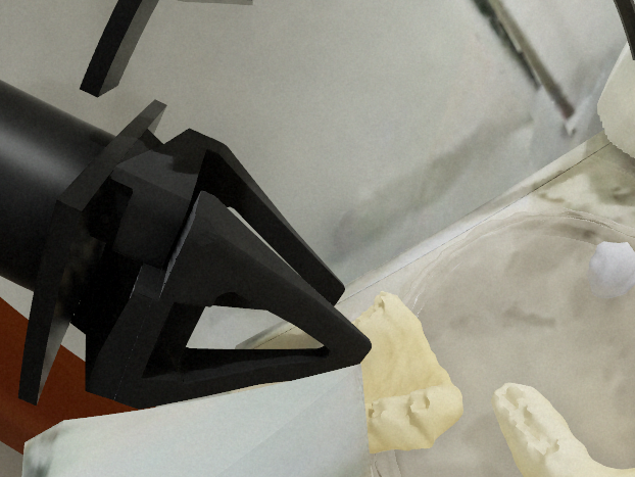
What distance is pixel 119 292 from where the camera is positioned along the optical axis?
0.134 metres

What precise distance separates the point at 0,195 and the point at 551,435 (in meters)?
0.154

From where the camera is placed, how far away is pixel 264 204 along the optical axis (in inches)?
6.34

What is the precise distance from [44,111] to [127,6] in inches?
1.65

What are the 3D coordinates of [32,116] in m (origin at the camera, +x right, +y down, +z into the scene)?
(-0.083, -0.034, 0.107)

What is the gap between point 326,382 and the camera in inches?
3.10

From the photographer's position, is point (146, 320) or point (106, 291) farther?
point (106, 291)

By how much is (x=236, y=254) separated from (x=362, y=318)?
0.269 ft

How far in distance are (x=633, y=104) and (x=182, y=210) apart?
15.7 cm

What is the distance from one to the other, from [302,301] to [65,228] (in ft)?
0.220

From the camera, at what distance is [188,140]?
0.154 metres

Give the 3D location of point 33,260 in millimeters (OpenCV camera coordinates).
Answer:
(-79, 7, 106)

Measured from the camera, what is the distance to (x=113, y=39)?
0.326ft

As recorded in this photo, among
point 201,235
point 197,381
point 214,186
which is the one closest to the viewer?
point 201,235

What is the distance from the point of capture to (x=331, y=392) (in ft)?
0.254

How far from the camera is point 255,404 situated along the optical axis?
6.4 cm

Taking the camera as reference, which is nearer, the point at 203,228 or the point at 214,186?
the point at 203,228

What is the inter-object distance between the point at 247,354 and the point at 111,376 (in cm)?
4.4

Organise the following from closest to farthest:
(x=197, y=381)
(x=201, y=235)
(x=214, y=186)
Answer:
(x=201, y=235) → (x=197, y=381) → (x=214, y=186)

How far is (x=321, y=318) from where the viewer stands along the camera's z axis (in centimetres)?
13.1

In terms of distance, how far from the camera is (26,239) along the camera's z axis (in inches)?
4.05

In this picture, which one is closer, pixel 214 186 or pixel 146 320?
pixel 146 320

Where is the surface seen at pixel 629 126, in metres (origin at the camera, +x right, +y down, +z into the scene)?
(0.119, -0.043, 0.137)
